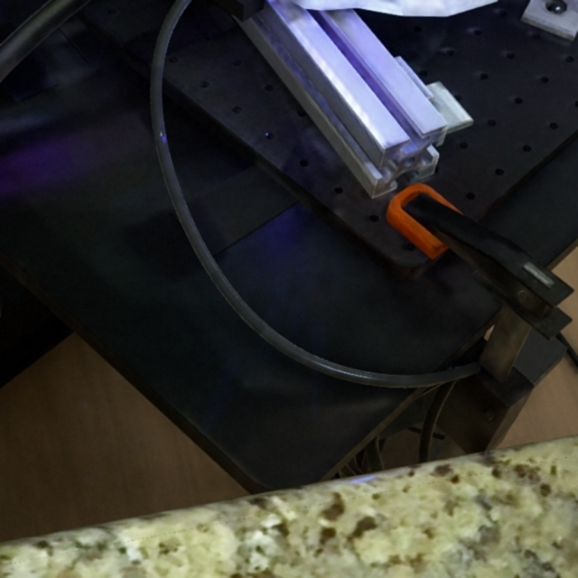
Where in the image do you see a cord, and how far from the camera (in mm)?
[157, 75], 648 mm

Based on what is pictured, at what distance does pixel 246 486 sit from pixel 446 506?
156 mm

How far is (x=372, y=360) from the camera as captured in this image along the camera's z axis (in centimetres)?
64.3

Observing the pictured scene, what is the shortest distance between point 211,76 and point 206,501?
732mm

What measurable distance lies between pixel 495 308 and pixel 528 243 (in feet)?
0.162

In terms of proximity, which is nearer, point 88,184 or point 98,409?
point 88,184

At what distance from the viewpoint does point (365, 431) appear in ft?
2.033

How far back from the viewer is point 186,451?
1399mm

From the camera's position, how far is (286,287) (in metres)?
0.663

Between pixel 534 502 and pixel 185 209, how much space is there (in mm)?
239

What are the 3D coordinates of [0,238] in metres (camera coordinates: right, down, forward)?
(-0.148, -0.026, 0.661)

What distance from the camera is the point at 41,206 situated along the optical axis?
2.217 feet

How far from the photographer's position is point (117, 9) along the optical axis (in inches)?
29.39

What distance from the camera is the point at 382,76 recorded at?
2.222 feet

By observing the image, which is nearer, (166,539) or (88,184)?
(166,539)

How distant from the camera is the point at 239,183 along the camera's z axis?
69.6cm

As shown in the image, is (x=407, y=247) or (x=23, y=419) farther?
(x=23, y=419)

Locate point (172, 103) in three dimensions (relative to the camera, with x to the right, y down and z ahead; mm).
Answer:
(-66, -105, 727)
